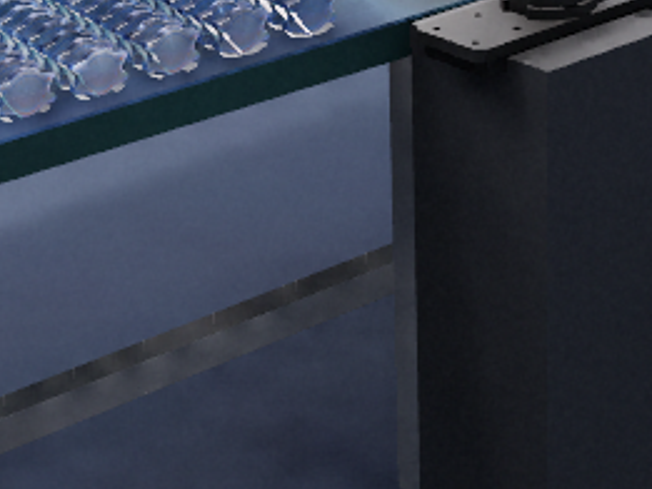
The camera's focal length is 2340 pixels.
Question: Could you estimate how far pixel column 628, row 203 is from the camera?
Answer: 1.71 meters

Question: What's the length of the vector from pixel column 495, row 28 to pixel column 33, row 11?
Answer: 0.33 meters

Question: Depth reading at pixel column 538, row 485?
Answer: 1.75 meters

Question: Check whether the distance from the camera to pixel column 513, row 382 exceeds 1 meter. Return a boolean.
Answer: true

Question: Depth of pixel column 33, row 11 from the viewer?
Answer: 1.66 meters

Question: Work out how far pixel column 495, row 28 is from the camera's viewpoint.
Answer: 1.65 meters

